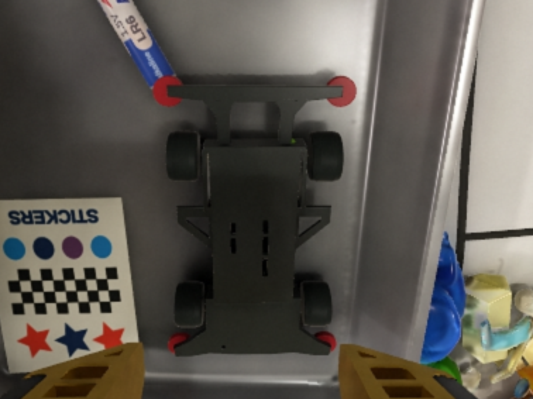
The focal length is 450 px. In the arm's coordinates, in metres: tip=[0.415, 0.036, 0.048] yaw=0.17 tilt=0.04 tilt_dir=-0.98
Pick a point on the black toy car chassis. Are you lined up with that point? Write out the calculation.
Black toy car chassis: at (248, 303)
Going straight down, the gripper lands at: (241, 261)
Offset right in the image ≈ 0.004 m
Offset up in the image ≈ -0.026 m
Image right, in the arm's axes = (cos(yaw), sin(yaw)) = (cos(0.17), sin(0.17)) = (0.986, 0.169)
Image up, in the arm's axes = (-sin(yaw), cos(yaw)) = (-0.169, 0.986)
Move = offset right × image right + offset up × image up = 0.004 × (0.986, 0.169) + (-0.026) × (-0.169, 0.986) = (0.008, -0.025) m
Target = tip + move = (0.415, 0.036) + (0.008, -0.025) = (0.423, 0.011) m
Distance to move = √(0.008² + (-0.025)²) = 0.026 m
Lined up (within 0.02 m)? 0.026 ≥ 0.02, so no
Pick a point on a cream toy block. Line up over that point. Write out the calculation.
Cream toy block: at (487, 315)
Going straight down, the gripper lands at: (241, 261)
Offset right in the image ≈ 0.127 m
Offset up in the image ≈ -0.038 m
Image right, in the arm's axes = (cos(yaw), sin(yaw)) = (cos(0.17), sin(0.17)) = (0.986, 0.169)
Image up, in the arm's axes = (-sin(yaw), cos(yaw)) = (-0.169, 0.986)
Move = offset right × image right + offset up × image up = 0.127 × (0.986, 0.169) + (-0.038) × (-0.169, 0.986) = (0.132, -0.016) m
Target = tip + move = (0.415, 0.036) + (0.132, -0.016) = (0.547, 0.020) m
Distance to move = √(0.132² + (-0.016)²) = 0.133 m
Lined up already (within 0.02 m)? 0.133 ≥ 0.02, so no
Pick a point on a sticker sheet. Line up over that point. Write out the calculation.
Sticker sheet: at (66, 293)
Going straight down, the gripper lands at: (241, 261)
Offset right in the image ≈ -0.090 m
Offset up in the image ≈ -0.030 m
Image right, in the arm's axes = (cos(yaw), sin(yaw)) = (cos(0.17), sin(0.17)) = (0.986, 0.169)
Image up, in the arm's axes = (-sin(yaw), cos(yaw)) = (-0.169, 0.986)
Move = offset right × image right + offset up × image up = -0.090 × (0.986, 0.169) + (-0.030) × (-0.169, 0.986) = (-0.084, -0.045) m
Target = tip + move = (0.415, 0.036) + (-0.084, -0.045) = (0.331, -0.009) m
Distance to move = √((-0.084)² + (-0.045)²) = 0.095 m
Lined up already (within 0.02 m)? 0.095 ≥ 0.02, so no
